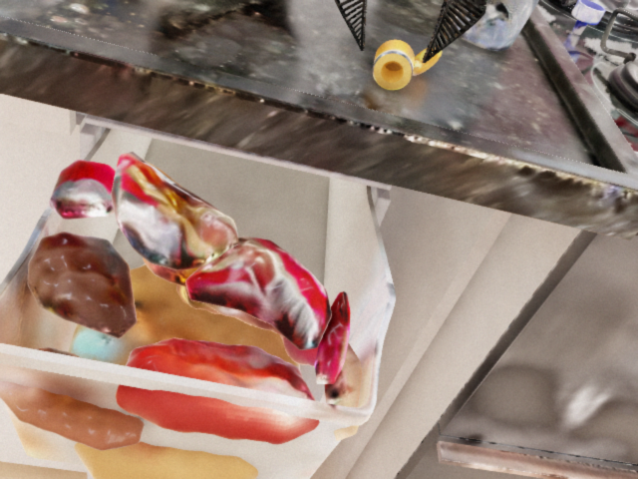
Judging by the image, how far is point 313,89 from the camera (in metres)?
0.391

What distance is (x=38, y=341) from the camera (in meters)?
0.404

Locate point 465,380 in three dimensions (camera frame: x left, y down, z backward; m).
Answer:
(-0.161, 0.156, -0.639)

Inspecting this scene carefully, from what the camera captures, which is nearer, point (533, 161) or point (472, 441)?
point (533, 161)

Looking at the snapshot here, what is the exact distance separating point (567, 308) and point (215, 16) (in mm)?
392

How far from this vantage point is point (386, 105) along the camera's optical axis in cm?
40.1

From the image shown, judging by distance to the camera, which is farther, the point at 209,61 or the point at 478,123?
the point at 478,123

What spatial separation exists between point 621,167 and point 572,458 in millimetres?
458

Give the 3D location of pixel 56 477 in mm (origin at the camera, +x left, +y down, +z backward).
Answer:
(477, 431, -1050)

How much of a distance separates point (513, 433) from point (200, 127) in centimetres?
52.7

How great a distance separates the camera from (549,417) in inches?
25.59

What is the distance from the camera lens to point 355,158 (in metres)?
0.368

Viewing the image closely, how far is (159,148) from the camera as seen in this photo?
2.333 feet

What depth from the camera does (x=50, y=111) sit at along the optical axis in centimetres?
48.8

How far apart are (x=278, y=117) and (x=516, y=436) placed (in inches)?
20.33

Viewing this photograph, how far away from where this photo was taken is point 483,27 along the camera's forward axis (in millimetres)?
512

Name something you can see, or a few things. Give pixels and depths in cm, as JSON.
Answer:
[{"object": "shiny wrapper", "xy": [197, 239], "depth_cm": 33.1}, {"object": "red wrapper", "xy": [230, 426], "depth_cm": 33.2}]

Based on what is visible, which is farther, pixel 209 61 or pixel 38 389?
pixel 209 61
